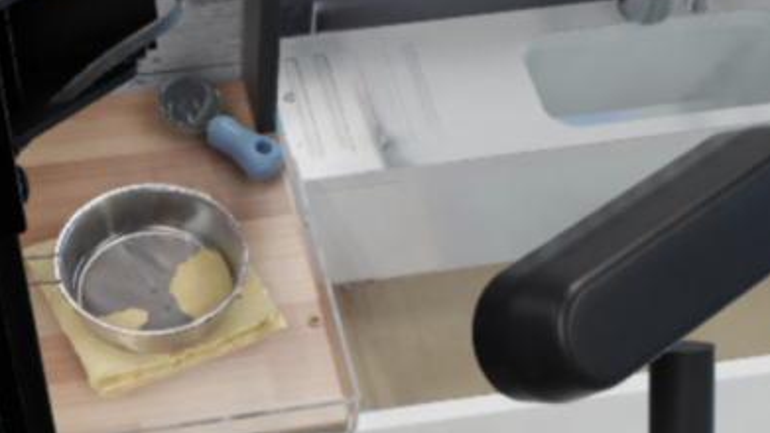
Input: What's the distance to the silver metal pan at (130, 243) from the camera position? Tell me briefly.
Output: About 0.744 meters.
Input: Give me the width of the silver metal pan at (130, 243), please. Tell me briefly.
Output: The silver metal pan at (130, 243): about 0.098 meters.
